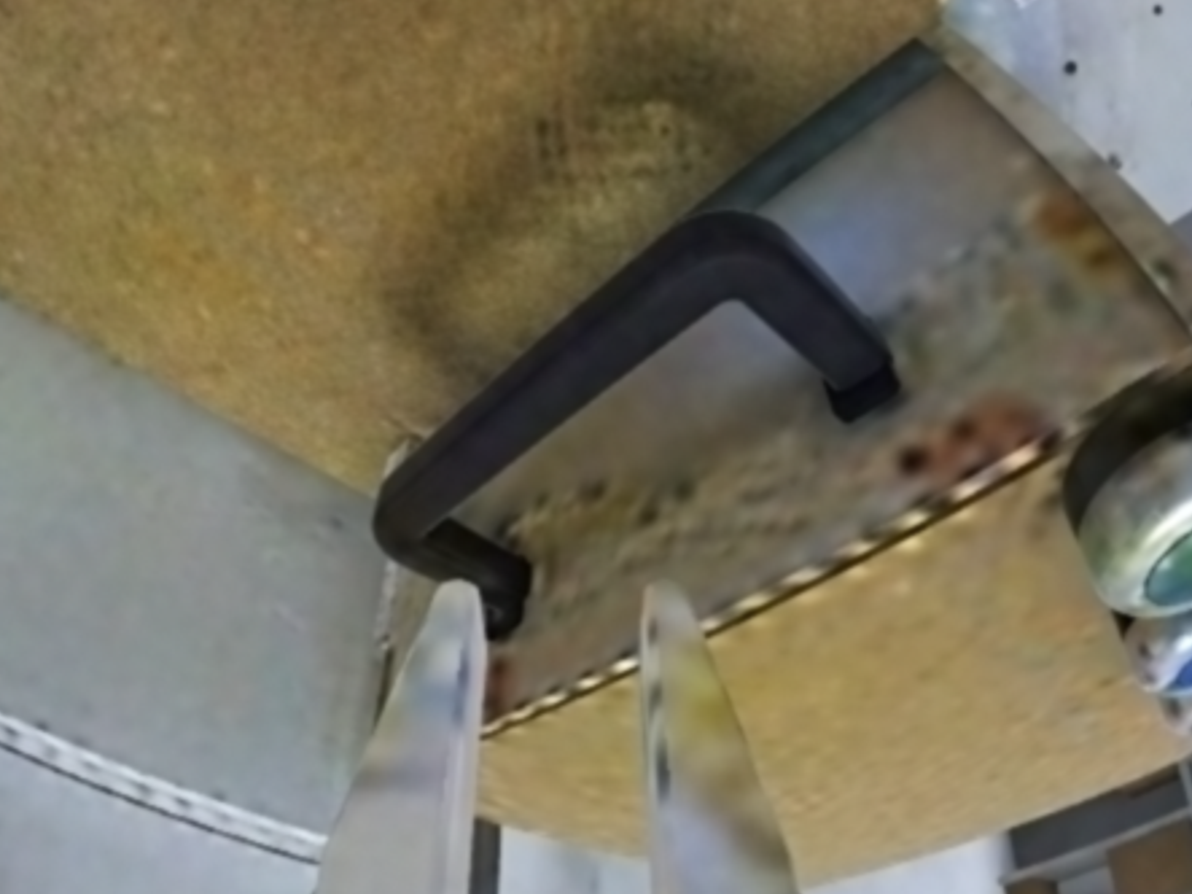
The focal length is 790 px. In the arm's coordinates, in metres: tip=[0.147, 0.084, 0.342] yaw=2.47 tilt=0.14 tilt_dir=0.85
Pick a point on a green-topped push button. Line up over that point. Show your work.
Green-topped push button: pixel (1109, 504)
Where the gripper would land: (576, 33)
Offset right in the image ≈ 0.140 m
Offset up in the image ≈ -0.035 m
Image right, in the arm's axes = (cos(yaw), sin(yaw)) = (cos(2.47), sin(2.47)) = (-0.783, 0.622)
Image up, in the arm's axes = (-sin(yaw), cos(yaw)) = (-0.622, -0.783)
Move = offset right · image right + offset up · image up = 0.140 · (-0.783, 0.622) + (-0.035) · (-0.622, -0.783) = (-0.088, 0.114) m
New position = tip + move = (0.147, 0.084) + (-0.088, 0.114) = (0.059, 0.198) m
Distance to move = √((-0.088)² + 0.114²) = 0.144 m
Already lined up (within 0.02 m)? 0.144 ≥ 0.02, so no
